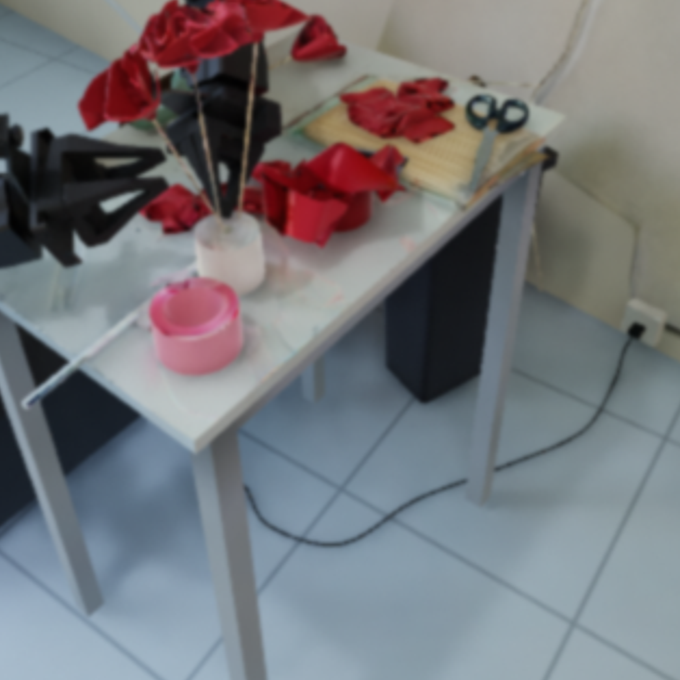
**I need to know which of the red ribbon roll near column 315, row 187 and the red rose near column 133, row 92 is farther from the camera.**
red ribbon roll

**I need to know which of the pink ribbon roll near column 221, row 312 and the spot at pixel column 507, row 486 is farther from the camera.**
spot at pixel column 507, row 486

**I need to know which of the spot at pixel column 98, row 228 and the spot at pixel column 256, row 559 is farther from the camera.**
spot at pixel column 256, row 559

